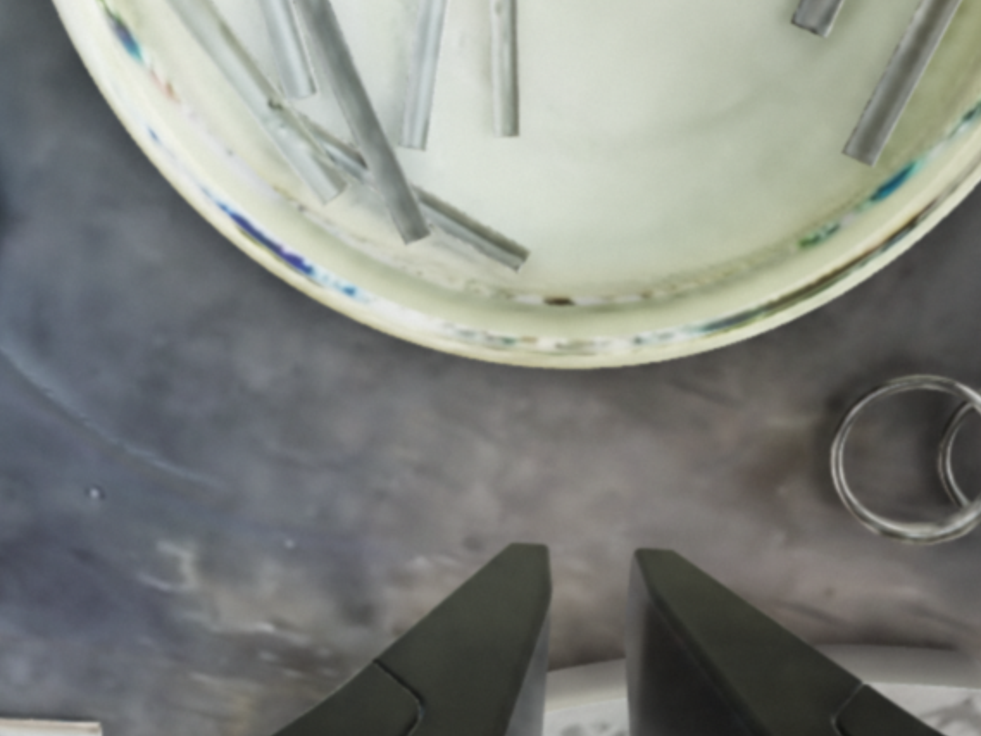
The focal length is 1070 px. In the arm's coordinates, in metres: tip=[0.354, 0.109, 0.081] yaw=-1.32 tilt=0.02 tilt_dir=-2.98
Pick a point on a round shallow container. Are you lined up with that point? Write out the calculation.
Round shallow container: at (652, 49)
Where the gripper would land: (575, 469)
Gap right in the picture ~ 0.005 m
Gap up in the picture ~ 0.053 m
Picture right, in the arm's axes = (cos(yaw), sin(yaw)) = (cos(-1.32), sin(-1.32)) = (0.248, -0.969)
Picture up, in the arm's axes = (-sin(yaw), cos(yaw)) = (0.969, 0.248)
Move = gap right * picture right + gap up * picture up = 0.005 * (0.248, -0.969) + 0.053 * (0.969, 0.248) = (0.053, 0.008) m
Target = tip + move = (0.354, 0.109) + (0.053, 0.008) = (0.407, 0.117) m
Distance to move = sqrt(0.053**2 + 0.008**2) = 0.054 m
Lined up (within 0.02 m)? 0.054 >= 0.02, so no
